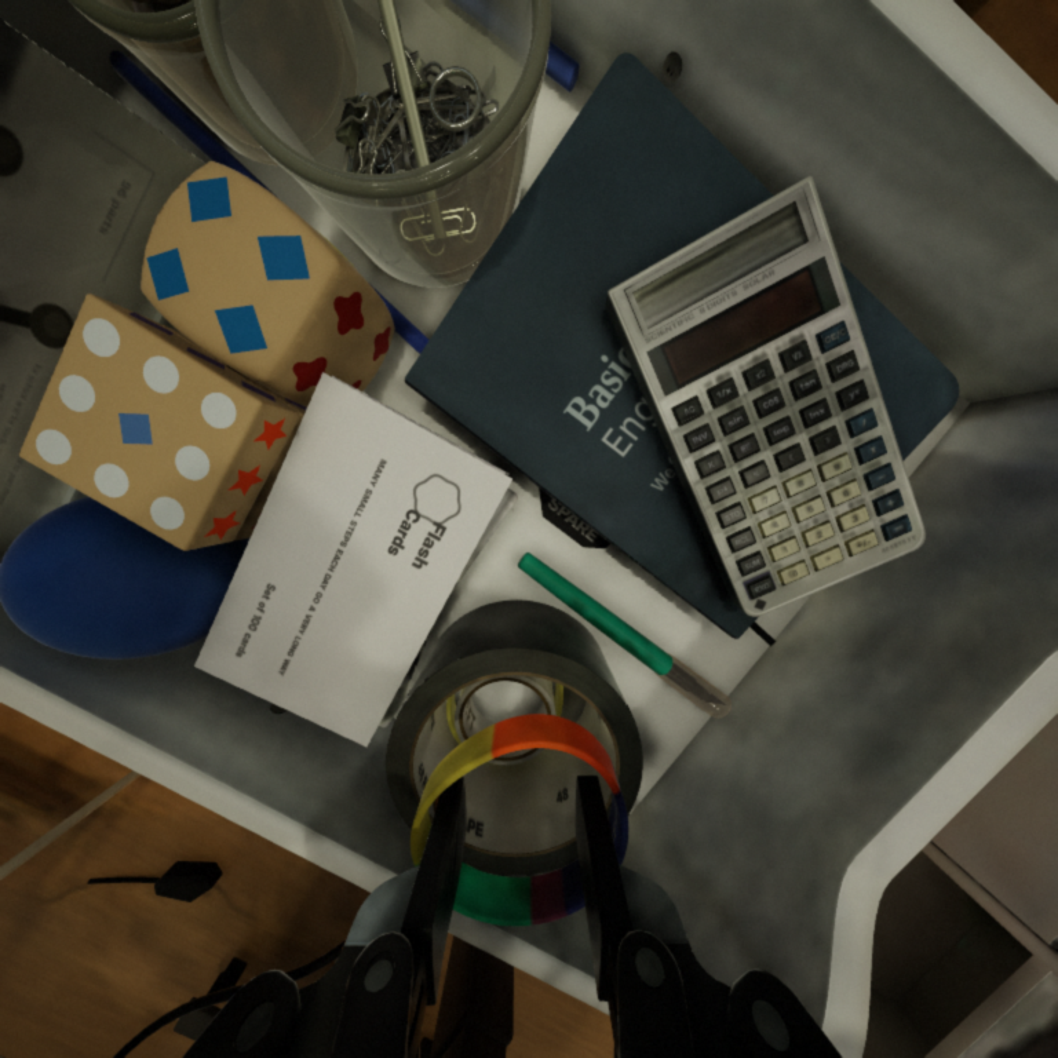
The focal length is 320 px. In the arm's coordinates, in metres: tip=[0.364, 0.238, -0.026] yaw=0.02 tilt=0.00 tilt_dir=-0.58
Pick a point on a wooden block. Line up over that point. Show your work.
Wooden block: pixel (205, 239)
Going straight down, the gripper lands at: (524, 682)
Gap right in the image ≈ -0.090 m
Gap up in the image ≈ 0.175 m
Image right, in the arm's axes = (cos(yaw), sin(yaw)) = (cos(0.02), sin(0.02)) = (1.000, 0.020)
Image up, in the arm's axes = (-sin(yaw), cos(yaw)) = (-0.020, 1.000)
Move = gap right × image right + gap up × image up = -0.090 × (1.000, 0.020) + 0.175 × (-0.020, 1.000) = (-0.093, 0.173) m
Goal = tip + move = (0.364, 0.238) + (-0.093, 0.173) = (0.271, 0.411) m
Distance to move = √((-0.093)² + 0.173²) = 0.196 m
Lined up before the move (within 0.02 m)? 0.196 ≥ 0.02, so no
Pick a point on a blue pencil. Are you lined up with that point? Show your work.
Blue pencil: pixel (211, 146)
Going straight down, the gripper lands at: (524, 682)
Gap right in the image ≈ -0.124 m
Gap up in the image ≈ 0.240 m
Image right, in the arm's axes = (cos(yaw), sin(yaw)) = (cos(0.02), sin(0.02)) = (1.000, 0.020)
Image up, in the arm's axes = (-sin(yaw), cos(yaw)) = (-0.020, 1.000)
Move = gap right × image right + gap up × image up = -0.124 × (1.000, 0.020) + 0.240 × (-0.020, 1.000) = (-0.129, 0.238) m
Goal = tip + move = (0.364, 0.238) + (-0.129, 0.238) = (0.235, 0.476) m
Distance to move = √((-0.129)² + 0.238²) = 0.271 m
Lined up (within 0.02 m)? 0.271 ≥ 0.02, so no
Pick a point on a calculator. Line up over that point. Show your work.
Calculator: pixel (785, 470)
Going straight down, the gripper lands at: (524, 682)
Gap right in the image ≈ 0.096 m
Gap up in the image ≈ 0.110 m
Image right, in the arm's axes = (cos(yaw), sin(yaw)) = (cos(0.02), sin(0.02)) = (1.000, 0.020)
Image up, in the arm's axes = (-sin(yaw), cos(yaw)) = (-0.020, 1.000)
Move = gap right × image right + gap up × image up = 0.096 × (1.000, 0.020) + 0.110 × (-0.020, 1.000) = (0.094, 0.112) m
Goal = tip + move = (0.364, 0.238) + (0.094, 0.112) = (0.458, 0.350) m
Distance to move = √(0.094² + 0.112²) = 0.146 m
Lined up before the move (within 0.02 m)? 0.146 ≥ 0.02, so no
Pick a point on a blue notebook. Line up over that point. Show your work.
Blue notebook: pixel (559, 245)
Going straight down, the gripper lands at: (524, 682)
Gap right in the image ≈ 0.014 m
Gap up in the image ≈ 0.191 m
Image right, in the arm's axes = (cos(yaw), sin(yaw)) = (cos(0.02), sin(0.02)) = (1.000, 0.020)
Image up, in the arm's axes = (-sin(yaw), cos(yaw)) = (-0.020, 1.000)
Move = gap right × image right + gap up × image up = 0.014 × (1.000, 0.020) + 0.191 × (-0.020, 1.000) = (0.010, 0.191) m
Goal = tip + move = (0.364, 0.238) + (0.010, 0.191) = (0.374, 0.429) m
Distance to move = √(0.010² + 0.191²) = 0.191 m
Lined up before the move (within 0.02 m)? 0.191 ≥ 0.02, so no
